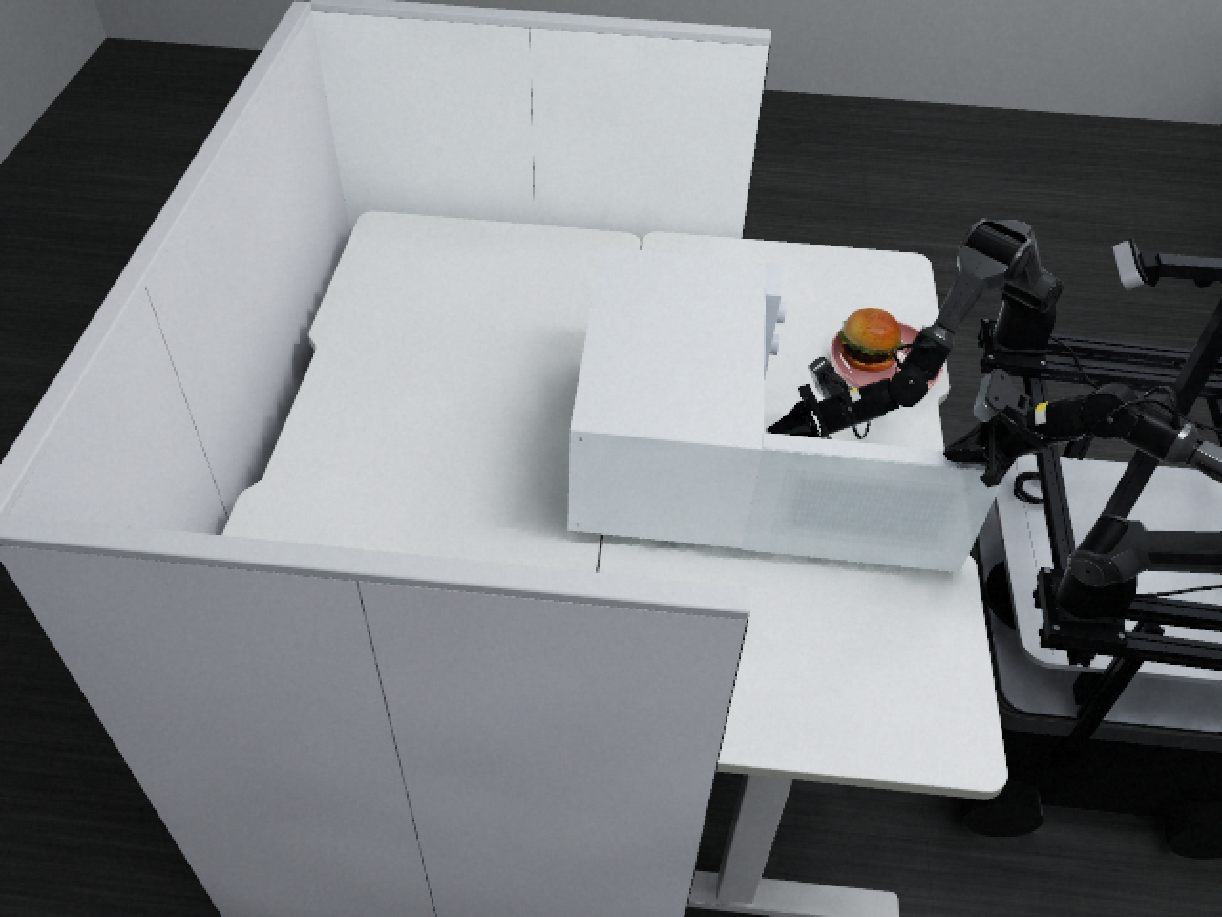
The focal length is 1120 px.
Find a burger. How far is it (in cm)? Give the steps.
Pixel: (867, 341)
Edges: (867, 307), (874, 372)
Size in pixels = sqrt((874 - 867)**2 + (372 - 307)**2) = 65 px
Actual size ~ 11.9 cm
Depth = focal length * actual size / size in pixels = 1120 * 11.9 / 65 = 205.0 cm
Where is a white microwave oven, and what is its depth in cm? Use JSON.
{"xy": [676, 339], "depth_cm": 173.5}
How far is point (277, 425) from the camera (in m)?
2.103
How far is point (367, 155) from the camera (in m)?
2.294
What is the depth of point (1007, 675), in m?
2.050
